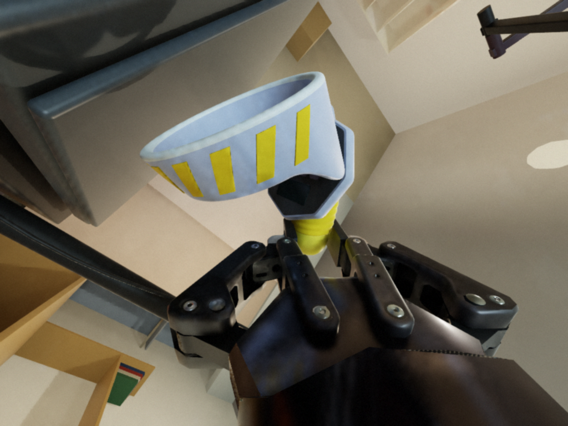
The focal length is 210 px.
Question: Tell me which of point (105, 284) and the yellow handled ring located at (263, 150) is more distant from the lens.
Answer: point (105, 284)

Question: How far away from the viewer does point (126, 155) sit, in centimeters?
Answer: 17.3 cm

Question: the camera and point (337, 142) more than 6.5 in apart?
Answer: no

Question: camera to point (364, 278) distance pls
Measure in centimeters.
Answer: 9.0 cm

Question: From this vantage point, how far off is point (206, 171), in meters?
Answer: 0.072 m

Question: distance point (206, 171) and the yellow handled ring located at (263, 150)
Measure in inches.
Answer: 0.8 in

